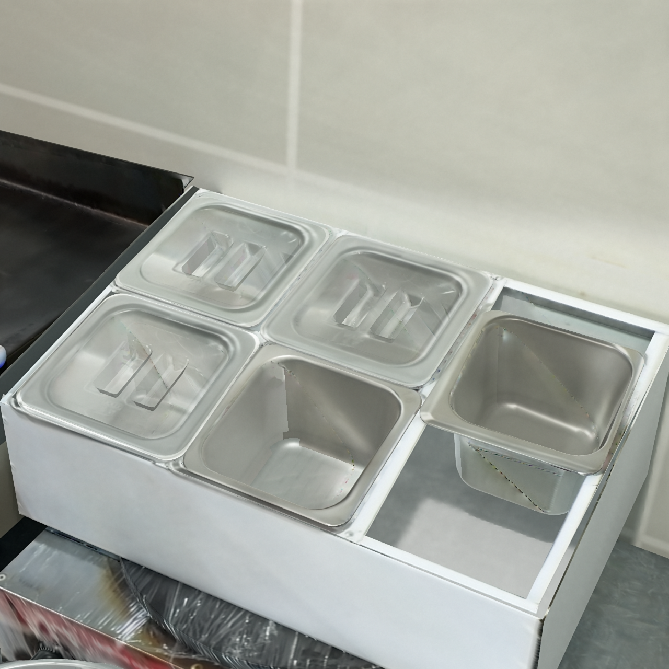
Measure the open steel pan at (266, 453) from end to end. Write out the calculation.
Actual size ≈ 15.9 cm
Edge pixels: (222, 400), (385, 464)
Size in the image = √((385 - 222)² + (464 - 400)²) = 175 px
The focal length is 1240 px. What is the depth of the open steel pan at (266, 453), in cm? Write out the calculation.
Distance from the camera = focal length · actual size / size in the image = 1240 · 15.9 / 175 = 112.7 cm
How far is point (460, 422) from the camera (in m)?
1.072
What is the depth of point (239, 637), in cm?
106.0
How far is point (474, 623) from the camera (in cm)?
95.9
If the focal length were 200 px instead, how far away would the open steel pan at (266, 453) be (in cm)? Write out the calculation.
Distance from the camera = focal length · actual size / size in the image = 200 · 15.9 / 175 = 18.2 cm
